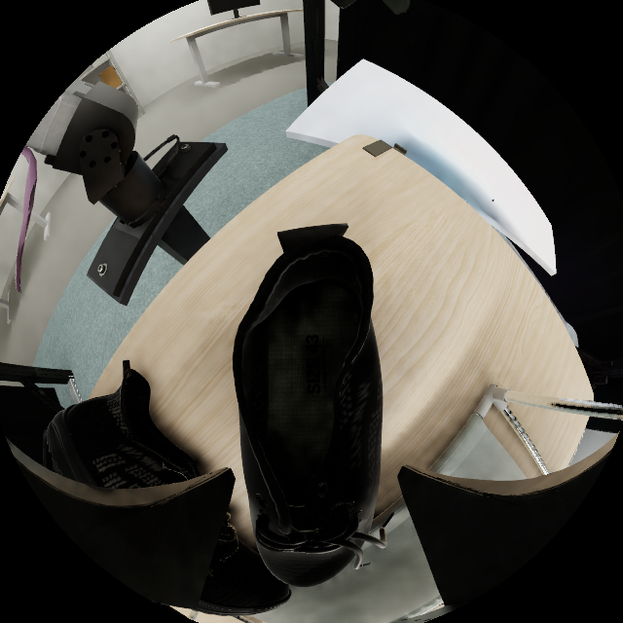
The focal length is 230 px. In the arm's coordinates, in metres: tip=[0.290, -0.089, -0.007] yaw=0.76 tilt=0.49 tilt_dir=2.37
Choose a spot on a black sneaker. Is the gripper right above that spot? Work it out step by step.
Black sneaker: pixel (299, 447)
Going straight down, the gripper lands at: (316, 435)
Error right in the picture ≈ -0.012 m
Error up in the picture ≈ -0.010 m
Picture right, in the arm's axes = (cos(yaw), sin(yaw)) = (cos(0.76), sin(0.76)) = (0.725, 0.689)
Picture up, in the arm's axes = (-sin(yaw), cos(yaw)) = (-0.689, 0.725)
Move = error right × picture right + error up × picture up = -0.012 × (0.725, 0.689) + (-0.010) × (-0.689, 0.725) = (-0.002, -0.016) m
New position = tip + move = (0.290, -0.089) + (-0.002, -0.016) = (0.288, -0.105) m
Distance to move = √((-0.002)² + (-0.016)²) = 0.016 m
Lined up (within 0.02 m)? 0.016 < 0.02, so yes
